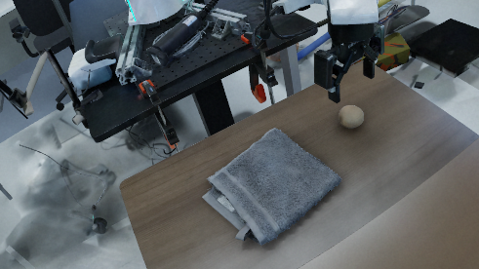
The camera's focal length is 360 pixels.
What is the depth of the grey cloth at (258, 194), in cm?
61.0
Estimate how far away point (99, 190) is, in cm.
163.3
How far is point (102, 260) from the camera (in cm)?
133.4
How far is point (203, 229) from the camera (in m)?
0.565
